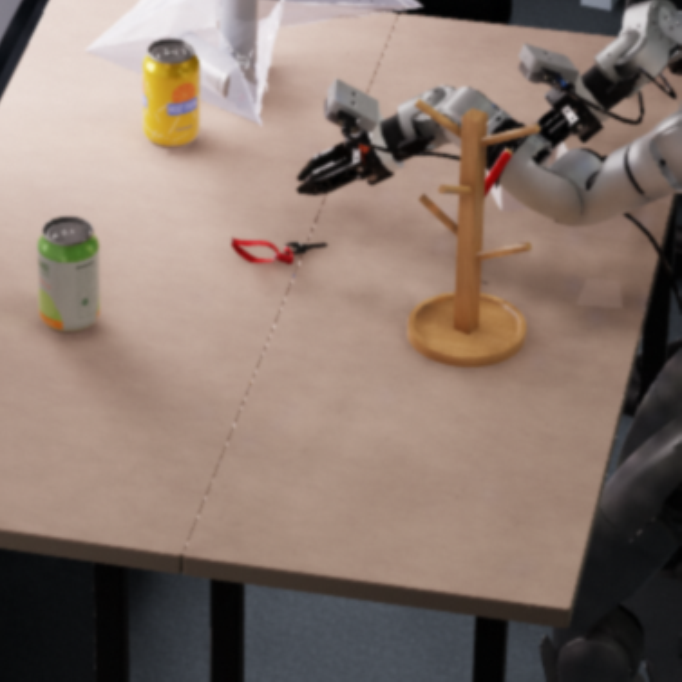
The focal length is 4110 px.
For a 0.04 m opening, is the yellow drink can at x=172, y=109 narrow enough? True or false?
false
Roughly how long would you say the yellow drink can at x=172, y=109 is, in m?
0.13
